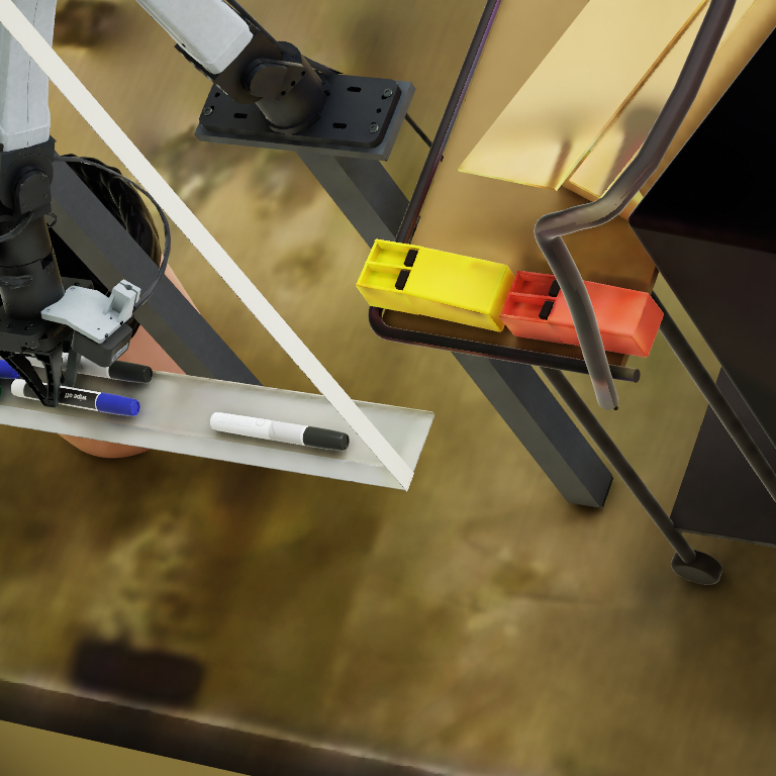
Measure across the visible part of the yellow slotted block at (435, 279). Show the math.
Real size ~ 6.2 cm
Opposite edges: (428, 316), (441, 250)
Size in the image = sqrt((441 - 428)**2 + (316 - 250)**2) = 67 px
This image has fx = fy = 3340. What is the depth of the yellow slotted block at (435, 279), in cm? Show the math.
Distance = focal length * real size / size in the image = 3340 * 6.2 / 67 = 309.1 cm
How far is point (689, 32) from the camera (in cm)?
293.8
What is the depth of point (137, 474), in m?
4.081
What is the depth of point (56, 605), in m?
4.039
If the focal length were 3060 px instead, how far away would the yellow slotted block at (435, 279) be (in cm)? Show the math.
Distance = focal length * real size / size in the image = 3060 * 6.2 / 67 = 283.2 cm
